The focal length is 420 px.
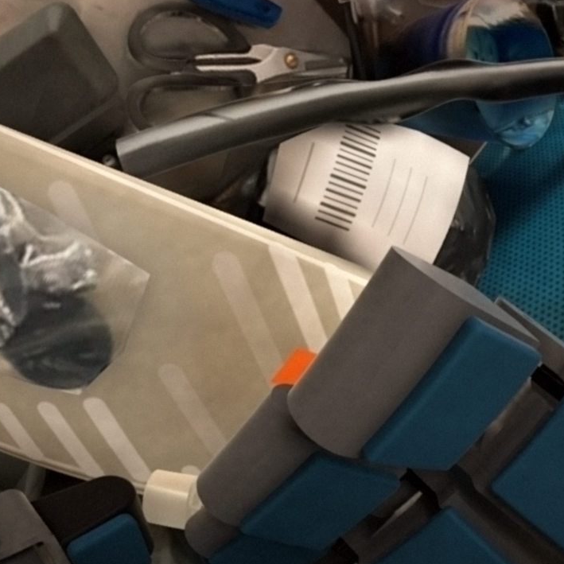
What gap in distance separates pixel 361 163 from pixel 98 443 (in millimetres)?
192

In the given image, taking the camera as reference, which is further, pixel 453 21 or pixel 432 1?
pixel 432 1

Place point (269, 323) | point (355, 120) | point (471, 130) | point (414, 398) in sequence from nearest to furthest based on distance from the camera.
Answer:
point (414, 398) < point (269, 323) < point (355, 120) < point (471, 130)

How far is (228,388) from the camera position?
18.6 cm

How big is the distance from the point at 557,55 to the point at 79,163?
37.8 cm

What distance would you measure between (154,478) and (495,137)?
0.276 m

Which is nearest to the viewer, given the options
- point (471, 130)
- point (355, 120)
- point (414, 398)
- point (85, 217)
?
point (414, 398)

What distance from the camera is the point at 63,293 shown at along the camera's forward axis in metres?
0.131

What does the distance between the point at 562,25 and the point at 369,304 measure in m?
0.360

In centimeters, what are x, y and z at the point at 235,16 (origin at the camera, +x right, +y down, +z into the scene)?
(-3.1, -19.5, 26.7)

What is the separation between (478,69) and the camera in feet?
0.679

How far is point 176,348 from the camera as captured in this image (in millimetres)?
170

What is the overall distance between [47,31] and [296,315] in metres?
0.206

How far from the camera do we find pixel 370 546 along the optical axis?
76 millimetres

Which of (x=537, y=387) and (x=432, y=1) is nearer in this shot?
(x=537, y=387)

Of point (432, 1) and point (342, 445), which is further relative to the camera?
point (432, 1)

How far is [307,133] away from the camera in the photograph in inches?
8.47

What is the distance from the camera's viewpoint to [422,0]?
27.7cm

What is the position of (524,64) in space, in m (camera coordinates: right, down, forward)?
(0.157, -0.127, 0.211)

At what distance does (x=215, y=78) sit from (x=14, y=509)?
28.4 centimetres

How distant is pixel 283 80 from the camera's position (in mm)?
296

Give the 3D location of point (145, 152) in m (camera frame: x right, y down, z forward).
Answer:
(-0.067, -0.063, 0.194)

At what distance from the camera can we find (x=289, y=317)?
0.184m
